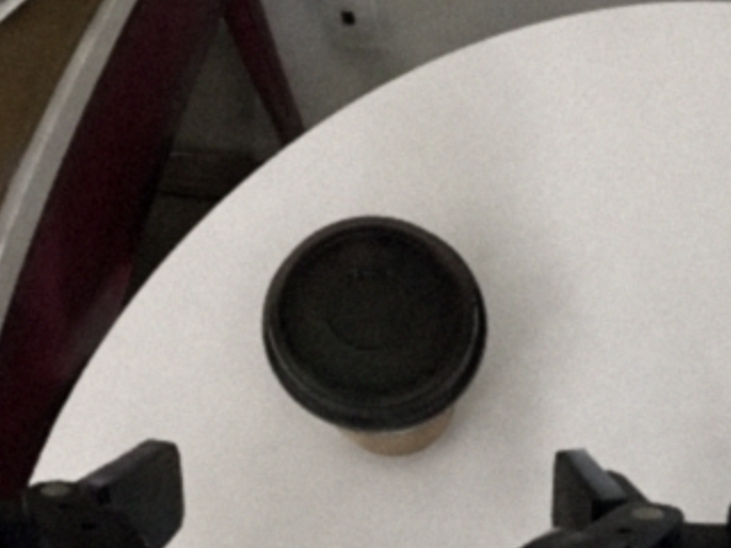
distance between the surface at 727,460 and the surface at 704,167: 0.17 metres.
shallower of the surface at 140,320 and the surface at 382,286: The surface at 382,286.
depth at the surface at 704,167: 0.35 metres.
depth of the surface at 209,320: 0.35 metres.
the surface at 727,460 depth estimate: 0.29 metres.
